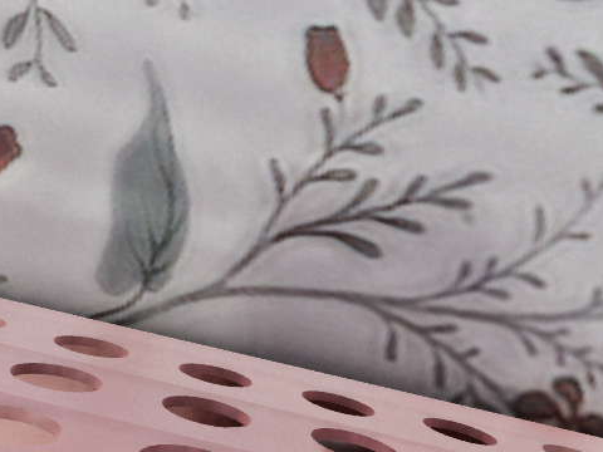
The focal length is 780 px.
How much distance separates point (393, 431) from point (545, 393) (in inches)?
1.59

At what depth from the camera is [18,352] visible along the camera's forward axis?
81 mm

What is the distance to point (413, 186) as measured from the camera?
0.11 meters

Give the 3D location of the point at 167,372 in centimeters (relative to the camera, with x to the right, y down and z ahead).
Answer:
(-1.5, 1.7, 8.8)

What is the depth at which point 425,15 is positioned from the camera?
113 millimetres

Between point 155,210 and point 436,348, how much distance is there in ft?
0.15

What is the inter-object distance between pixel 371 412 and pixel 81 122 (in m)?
0.06

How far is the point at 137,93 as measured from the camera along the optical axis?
0.11 metres

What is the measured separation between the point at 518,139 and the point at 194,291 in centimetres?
5.2

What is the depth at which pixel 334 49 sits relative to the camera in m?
0.11

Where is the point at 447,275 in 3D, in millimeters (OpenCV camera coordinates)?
(21, 7, 115)

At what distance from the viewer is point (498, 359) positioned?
116 millimetres

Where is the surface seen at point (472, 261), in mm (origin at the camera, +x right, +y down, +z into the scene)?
(25, 5, 115)

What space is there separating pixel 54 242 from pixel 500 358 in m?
0.07

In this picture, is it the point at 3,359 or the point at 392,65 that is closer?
the point at 3,359

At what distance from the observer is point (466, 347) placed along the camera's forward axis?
11.6 cm

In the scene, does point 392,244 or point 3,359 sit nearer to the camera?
point 3,359

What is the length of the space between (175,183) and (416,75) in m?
0.04

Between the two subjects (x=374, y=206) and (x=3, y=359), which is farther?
(x=374, y=206)

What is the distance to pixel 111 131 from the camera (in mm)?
112

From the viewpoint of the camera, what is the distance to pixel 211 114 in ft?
0.37
